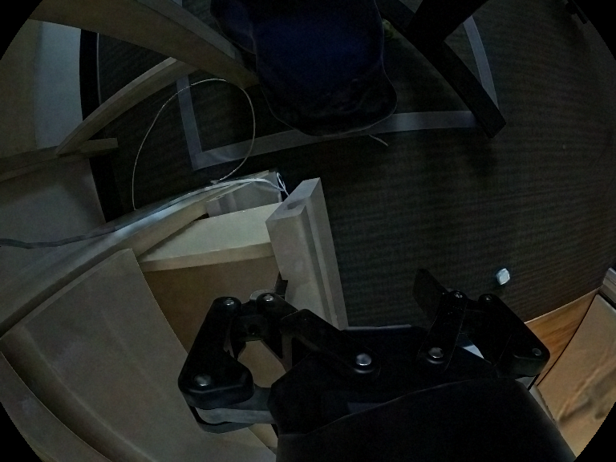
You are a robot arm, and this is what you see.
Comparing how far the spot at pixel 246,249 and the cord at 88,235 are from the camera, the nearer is the spot at pixel 246,249.
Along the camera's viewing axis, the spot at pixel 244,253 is 15 centimetres out.
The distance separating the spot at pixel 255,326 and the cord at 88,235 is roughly 25 centimetres.
